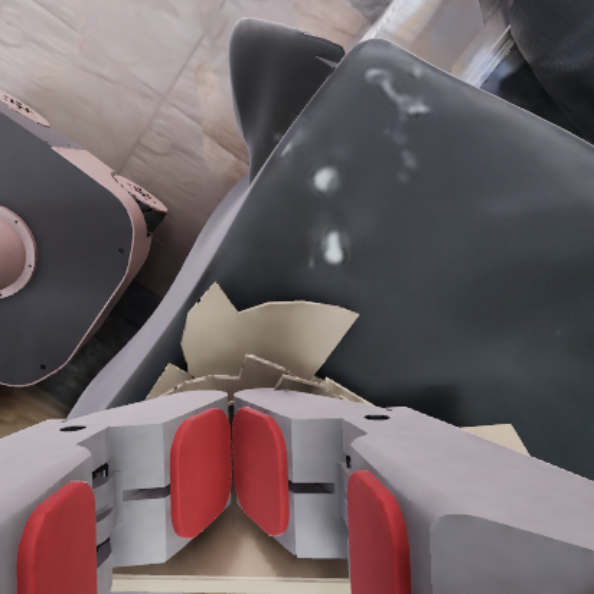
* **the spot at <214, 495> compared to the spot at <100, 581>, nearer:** spot at <100, 581>
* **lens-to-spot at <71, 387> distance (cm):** 121.5
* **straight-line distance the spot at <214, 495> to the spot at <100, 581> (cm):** 3.9
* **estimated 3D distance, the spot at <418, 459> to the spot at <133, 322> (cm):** 119.0
